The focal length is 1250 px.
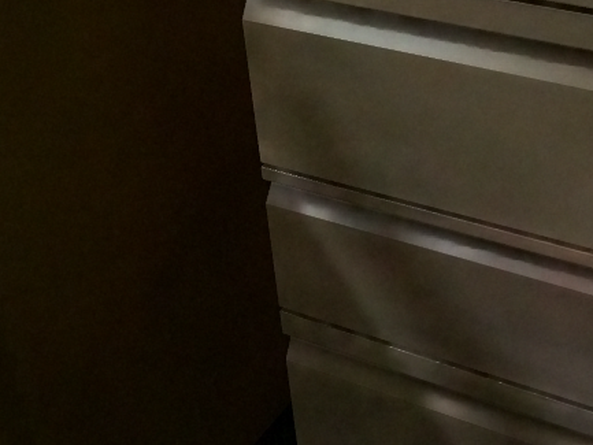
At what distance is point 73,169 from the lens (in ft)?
2.713

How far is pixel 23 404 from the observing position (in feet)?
2.821

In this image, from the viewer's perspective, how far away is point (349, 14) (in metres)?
0.730

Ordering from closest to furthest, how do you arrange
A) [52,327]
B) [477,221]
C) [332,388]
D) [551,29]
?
[551,29], [477,221], [52,327], [332,388]

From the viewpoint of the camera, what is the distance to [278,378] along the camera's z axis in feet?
3.810

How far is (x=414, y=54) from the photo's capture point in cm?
71.2

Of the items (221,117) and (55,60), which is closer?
(55,60)

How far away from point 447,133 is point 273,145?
130mm

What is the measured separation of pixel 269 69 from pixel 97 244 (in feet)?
0.625

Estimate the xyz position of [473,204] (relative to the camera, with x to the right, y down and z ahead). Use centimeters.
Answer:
(10.6, -1.1, 75.4)

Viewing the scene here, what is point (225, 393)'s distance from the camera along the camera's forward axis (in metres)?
1.083

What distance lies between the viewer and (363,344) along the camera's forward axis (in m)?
0.881

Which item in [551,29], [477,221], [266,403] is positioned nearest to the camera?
[551,29]

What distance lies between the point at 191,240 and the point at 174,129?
10.1 centimetres

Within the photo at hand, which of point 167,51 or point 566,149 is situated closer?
point 566,149

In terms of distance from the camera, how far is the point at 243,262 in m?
1.048

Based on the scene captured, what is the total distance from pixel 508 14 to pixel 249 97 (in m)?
0.355

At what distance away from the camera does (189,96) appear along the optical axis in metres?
0.917

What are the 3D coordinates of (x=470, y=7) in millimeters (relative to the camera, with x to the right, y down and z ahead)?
(93, -115, 674)

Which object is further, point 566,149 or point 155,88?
point 155,88

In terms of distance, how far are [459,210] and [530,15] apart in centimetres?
14.7

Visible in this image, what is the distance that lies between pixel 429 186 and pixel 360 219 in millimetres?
69

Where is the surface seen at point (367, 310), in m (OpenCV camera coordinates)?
(0.049, 0.060, 0.859)
